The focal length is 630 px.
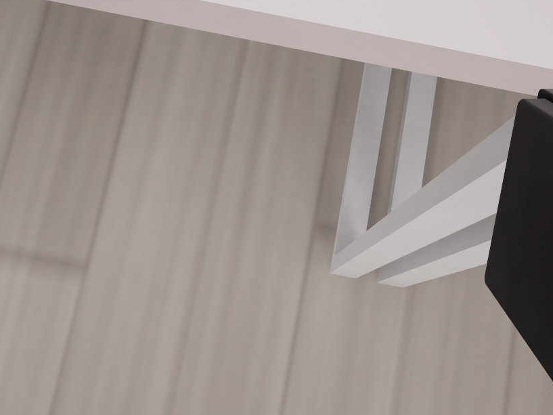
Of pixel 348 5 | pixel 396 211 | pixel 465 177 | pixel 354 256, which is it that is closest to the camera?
pixel 348 5

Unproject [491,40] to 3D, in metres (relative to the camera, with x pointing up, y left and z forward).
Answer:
(0.058, -0.074, 0.221)

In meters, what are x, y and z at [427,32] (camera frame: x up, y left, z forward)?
(0.060, -0.052, 0.220)

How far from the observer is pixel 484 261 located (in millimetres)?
635

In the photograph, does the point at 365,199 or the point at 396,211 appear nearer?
the point at 396,211

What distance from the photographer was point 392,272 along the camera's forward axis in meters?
0.864

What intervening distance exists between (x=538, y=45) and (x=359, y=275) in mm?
708

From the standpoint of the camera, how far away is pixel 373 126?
97.3cm

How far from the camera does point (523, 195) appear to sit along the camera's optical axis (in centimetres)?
7.9

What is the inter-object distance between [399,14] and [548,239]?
164mm

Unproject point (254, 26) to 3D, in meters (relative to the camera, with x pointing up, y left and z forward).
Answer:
(0.065, 0.008, 0.228)

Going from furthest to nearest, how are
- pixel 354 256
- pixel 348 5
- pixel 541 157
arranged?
pixel 354 256 → pixel 348 5 → pixel 541 157

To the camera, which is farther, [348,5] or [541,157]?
[348,5]

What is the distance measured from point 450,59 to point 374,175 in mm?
736

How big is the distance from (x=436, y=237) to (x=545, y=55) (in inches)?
14.00

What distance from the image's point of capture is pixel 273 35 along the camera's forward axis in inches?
9.14

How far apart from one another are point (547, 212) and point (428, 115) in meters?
0.943

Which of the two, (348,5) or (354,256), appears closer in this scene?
(348,5)

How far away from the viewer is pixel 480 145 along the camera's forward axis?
1.277ft

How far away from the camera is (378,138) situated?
97.0 cm

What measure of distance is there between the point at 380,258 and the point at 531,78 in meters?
0.511

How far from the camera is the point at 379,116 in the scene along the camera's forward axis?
3.206 ft

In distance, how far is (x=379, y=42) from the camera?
0.735 feet
